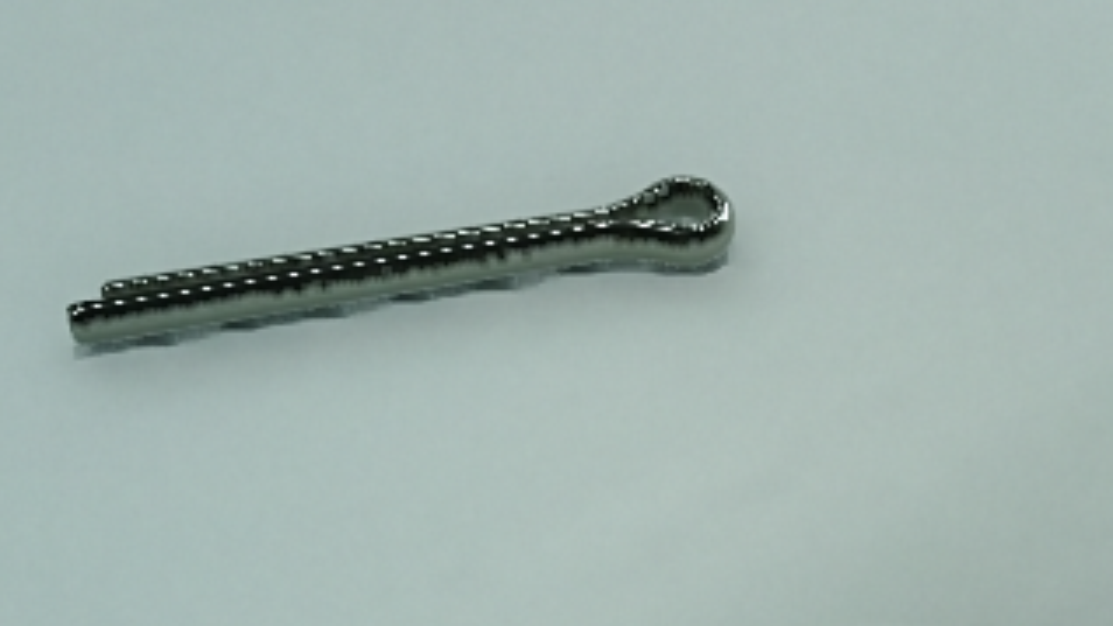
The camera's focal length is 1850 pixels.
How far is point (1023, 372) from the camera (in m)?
0.148
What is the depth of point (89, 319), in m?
0.140
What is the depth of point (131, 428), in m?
0.138
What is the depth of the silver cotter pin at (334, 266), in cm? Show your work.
Actual size ≈ 5.0 cm
Edge pixels: (98, 297), (734, 214)
Size in pixels = √((734 − 98)² + (297 − 214)²) = 641 px
Distance = focal length × actual size / size in pixels = 1850 × 5.0 / 641 = 14.4 cm
